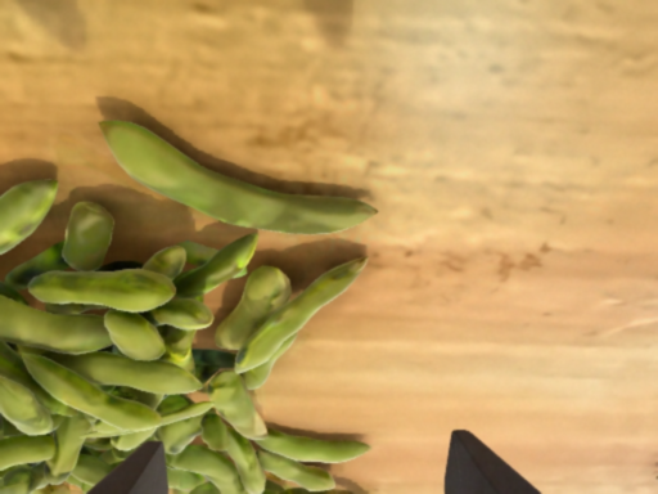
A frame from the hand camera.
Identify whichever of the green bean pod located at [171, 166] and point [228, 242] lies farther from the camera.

Point [228, 242].

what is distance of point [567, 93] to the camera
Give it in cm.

About 13.9 cm.

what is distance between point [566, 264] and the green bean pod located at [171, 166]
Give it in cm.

About 12.3 cm.

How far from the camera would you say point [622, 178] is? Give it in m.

About 0.159 m.

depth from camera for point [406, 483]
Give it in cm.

About 32.1 cm.

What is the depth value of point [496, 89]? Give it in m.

About 0.138 m.

